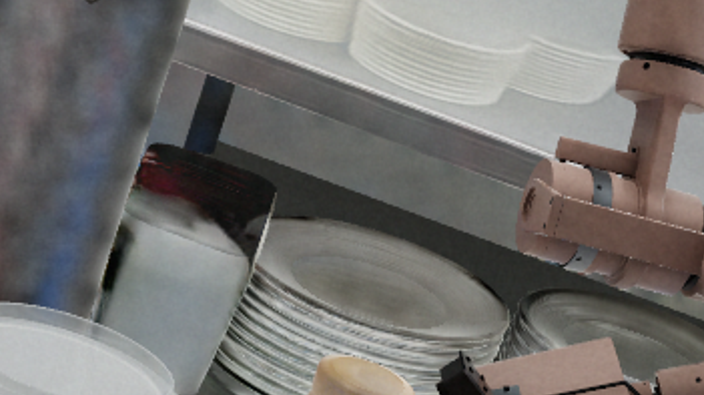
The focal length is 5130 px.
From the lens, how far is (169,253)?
4.542 meters

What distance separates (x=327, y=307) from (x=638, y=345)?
328mm

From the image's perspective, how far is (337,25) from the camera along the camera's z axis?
455.6 cm

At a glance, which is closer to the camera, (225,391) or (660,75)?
(660,75)

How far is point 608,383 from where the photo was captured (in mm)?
3150

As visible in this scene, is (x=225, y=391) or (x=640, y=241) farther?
(x=225, y=391)

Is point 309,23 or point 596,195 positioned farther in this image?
point 309,23

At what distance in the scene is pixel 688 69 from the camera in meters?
3.408

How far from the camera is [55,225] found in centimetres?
361.8

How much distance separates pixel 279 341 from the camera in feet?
14.956

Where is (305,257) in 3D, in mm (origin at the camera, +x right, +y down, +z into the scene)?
(-42, 55, 4684)

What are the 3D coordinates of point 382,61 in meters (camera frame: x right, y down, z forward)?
(0.026, -0.120, 4.499)

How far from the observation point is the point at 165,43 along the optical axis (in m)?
3.610

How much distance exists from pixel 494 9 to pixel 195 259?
1.358 feet

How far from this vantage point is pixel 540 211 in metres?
3.376

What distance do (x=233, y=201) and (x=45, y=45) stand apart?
3.650ft

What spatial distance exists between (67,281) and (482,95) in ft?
3.031
